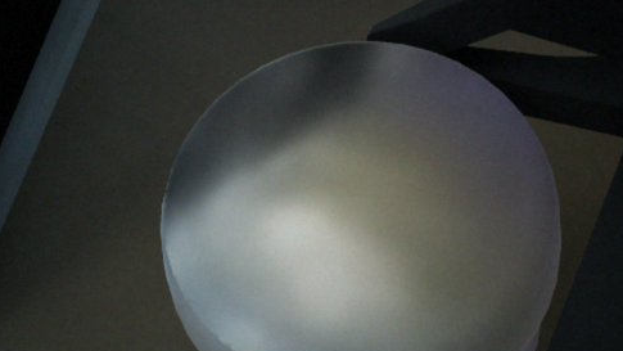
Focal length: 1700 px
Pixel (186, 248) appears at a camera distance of 28.9 centimetres.
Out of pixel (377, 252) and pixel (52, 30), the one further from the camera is pixel (52, 30).
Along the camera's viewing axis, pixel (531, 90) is 30.8 centimetres out.
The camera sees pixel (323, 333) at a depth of 27.9 centimetres.
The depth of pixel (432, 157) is 29.4 centimetres.
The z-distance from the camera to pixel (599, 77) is 30.6 centimetres.
